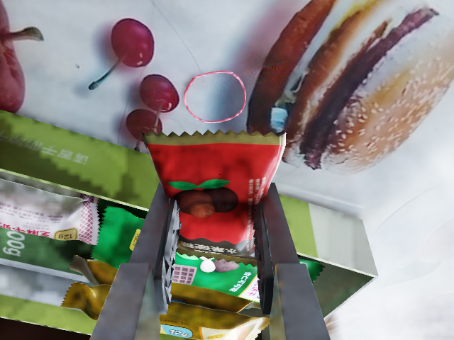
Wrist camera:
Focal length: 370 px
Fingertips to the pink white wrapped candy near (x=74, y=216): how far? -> 9.6cm
